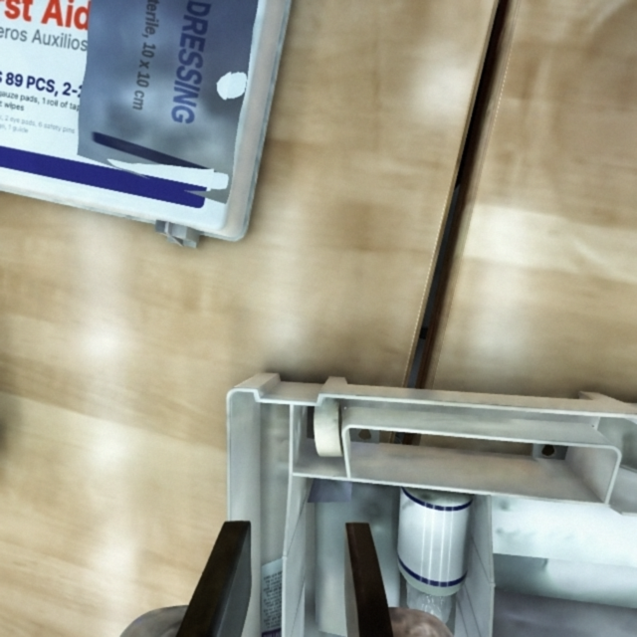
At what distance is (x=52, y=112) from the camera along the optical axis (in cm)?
18.8

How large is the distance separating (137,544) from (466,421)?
0.721 feet

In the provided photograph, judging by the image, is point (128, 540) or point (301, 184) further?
point (128, 540)

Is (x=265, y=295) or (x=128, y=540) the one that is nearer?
(x=265, y=295)

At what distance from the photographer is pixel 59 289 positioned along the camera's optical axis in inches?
9.03

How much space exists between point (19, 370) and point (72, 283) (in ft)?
0.23

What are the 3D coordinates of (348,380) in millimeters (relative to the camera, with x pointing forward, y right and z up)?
(208, 17, -35)

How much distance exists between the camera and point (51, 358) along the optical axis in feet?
0.77

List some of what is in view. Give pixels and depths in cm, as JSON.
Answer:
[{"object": "grey packet", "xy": [178, 53], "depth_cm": 17.2}]

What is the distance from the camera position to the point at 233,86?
174 millimetres

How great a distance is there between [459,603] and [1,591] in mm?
306

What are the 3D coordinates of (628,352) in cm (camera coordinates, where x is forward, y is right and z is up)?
(18.6, 15.5, -1.7)

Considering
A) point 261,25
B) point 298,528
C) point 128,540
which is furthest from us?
point 128,540

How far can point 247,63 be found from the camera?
0.17 metres

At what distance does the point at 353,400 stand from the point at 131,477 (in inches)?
6.13

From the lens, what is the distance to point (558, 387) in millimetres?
192

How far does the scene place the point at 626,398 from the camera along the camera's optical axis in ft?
0.62

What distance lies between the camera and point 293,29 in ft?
0.64
